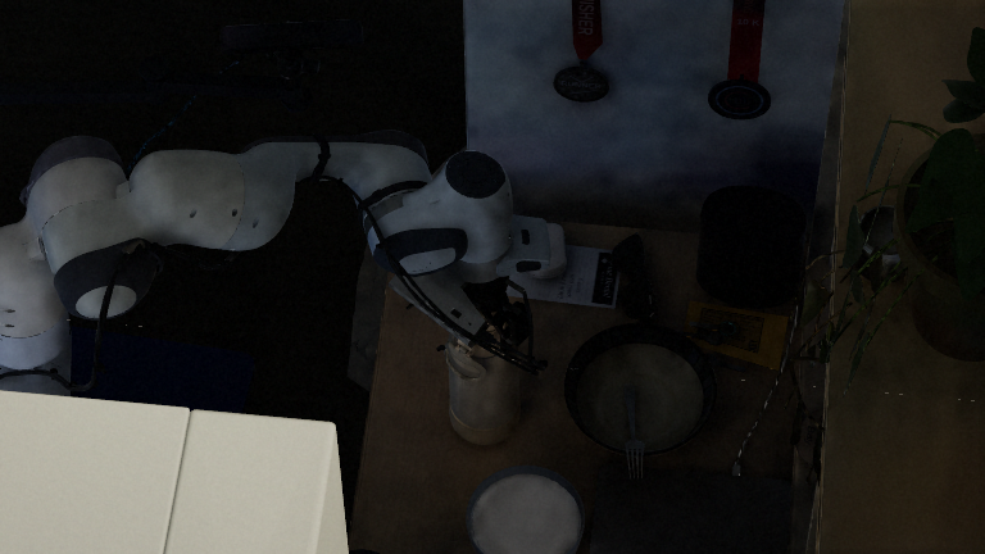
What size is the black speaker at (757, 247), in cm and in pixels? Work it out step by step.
Real span ≈ 13.8 cm
Opposite edges: (699, 240), (802, 253)
Span in the image = √((802 − 699)² + (253 − 240)²) = 104 px
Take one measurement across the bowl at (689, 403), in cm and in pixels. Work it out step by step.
Real span ≈ 20.1 cm
Opposite edges: (564, 390), (716, 390)
Span in the image = 716 − 564 = 152 px
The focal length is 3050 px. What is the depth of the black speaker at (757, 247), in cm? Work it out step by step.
Depth = focal length × real span ÷ span in the image = 3050 × 13.8 ÷ 104 = 404.7 cm
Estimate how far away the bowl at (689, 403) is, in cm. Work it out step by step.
Depth = focal length × real span ÷ span in the image = 3050 × 20.1 ÷ 152 = 403.3 cm
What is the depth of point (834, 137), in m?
3.93
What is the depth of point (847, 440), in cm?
316.9
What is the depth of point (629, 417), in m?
4.03
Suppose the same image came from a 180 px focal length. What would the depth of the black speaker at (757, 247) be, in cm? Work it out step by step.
Depth = focal length × real span ÷ span in the image = 180 × 13.8 ÷ 104 = 23.9 cm
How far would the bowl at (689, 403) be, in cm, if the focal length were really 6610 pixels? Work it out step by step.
Depth = focal length × real span ÷ span in the image = 6610 × 20.1 ÷ 152 = 874.1 cm
